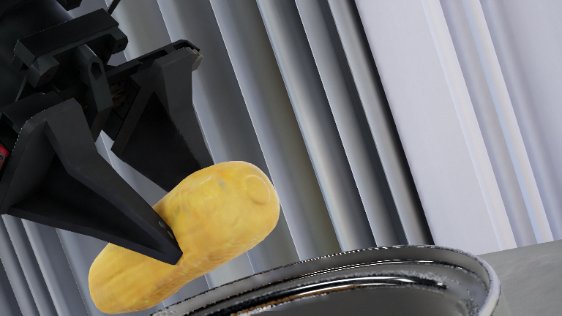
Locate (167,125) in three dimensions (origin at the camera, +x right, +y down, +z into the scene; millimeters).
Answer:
(-51, -15, 624)

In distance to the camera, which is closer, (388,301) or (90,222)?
(90,222)

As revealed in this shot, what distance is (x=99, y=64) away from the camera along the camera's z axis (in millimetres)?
608

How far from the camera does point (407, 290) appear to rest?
2.193 feet

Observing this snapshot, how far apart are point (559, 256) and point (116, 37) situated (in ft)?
1.674

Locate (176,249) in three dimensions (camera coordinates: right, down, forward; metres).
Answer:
(-0.044, 0.039, 0.584)

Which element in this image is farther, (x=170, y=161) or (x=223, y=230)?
(x=170, y=161)

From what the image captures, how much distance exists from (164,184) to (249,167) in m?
0.073

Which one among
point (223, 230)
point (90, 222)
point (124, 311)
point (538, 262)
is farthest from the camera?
point (538, 262)

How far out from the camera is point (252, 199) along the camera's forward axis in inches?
22.18

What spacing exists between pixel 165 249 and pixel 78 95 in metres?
0.082

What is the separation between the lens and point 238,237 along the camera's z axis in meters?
0.565

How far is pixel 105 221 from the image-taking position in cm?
60.0

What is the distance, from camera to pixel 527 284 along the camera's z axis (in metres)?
0.987

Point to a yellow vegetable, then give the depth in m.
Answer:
(241, 190), 0.564 m

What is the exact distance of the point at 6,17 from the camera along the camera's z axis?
608 mm

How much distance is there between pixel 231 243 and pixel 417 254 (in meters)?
0.143

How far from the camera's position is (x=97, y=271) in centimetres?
63.2
